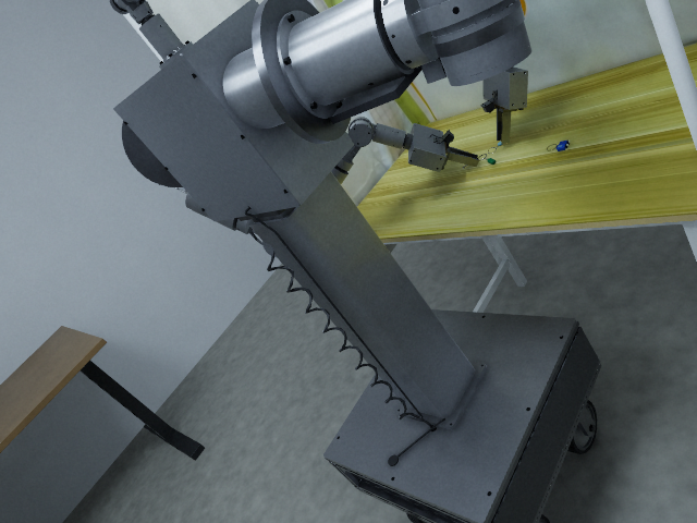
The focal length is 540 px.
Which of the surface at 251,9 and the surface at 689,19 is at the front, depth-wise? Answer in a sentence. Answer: The surface at 251,9 and the surface at 689,19 differ in depth, and the closer of them is the surface at 251,9.
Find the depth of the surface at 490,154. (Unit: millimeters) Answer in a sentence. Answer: The distance between the lens and the surface at 490,154 is 1399 millimetres.
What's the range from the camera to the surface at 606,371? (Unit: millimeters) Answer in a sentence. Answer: Relative to the camera, the surface at 606,371 sits at a depth of 1606 millimetres.
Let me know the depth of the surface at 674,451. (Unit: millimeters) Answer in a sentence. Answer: The camera's distance to the surface at 674,451 comes out to 1328 millimetres.
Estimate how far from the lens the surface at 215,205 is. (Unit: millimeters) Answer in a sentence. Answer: The distance between the lens and the surface at 215,205 is 1077 millimetres.
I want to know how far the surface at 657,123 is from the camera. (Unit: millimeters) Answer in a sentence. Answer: The surface at 657,123 is at a depth of 1077 millimetres.
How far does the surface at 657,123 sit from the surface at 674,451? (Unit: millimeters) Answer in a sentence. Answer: The vector from the surface at 674,451 to the surface at 657,123 has a length of 806 millimetres.
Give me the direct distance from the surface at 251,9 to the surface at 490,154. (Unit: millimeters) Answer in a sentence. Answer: In the real scene, the surface at 251,9 and the surface at 490,154 are separated by 771 millimetres, point to point.
